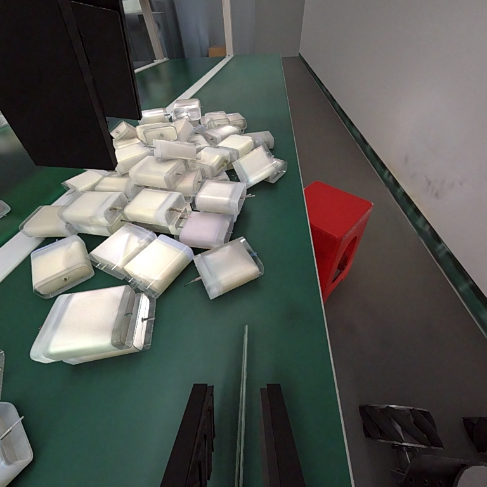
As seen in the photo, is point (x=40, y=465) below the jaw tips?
yes
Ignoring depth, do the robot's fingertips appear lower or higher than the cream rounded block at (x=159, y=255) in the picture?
lower
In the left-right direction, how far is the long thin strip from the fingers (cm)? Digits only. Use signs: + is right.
+0.2
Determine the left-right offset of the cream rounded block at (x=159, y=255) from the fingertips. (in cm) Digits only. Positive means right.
-7.3
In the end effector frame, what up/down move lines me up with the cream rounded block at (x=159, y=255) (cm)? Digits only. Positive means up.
+5.6
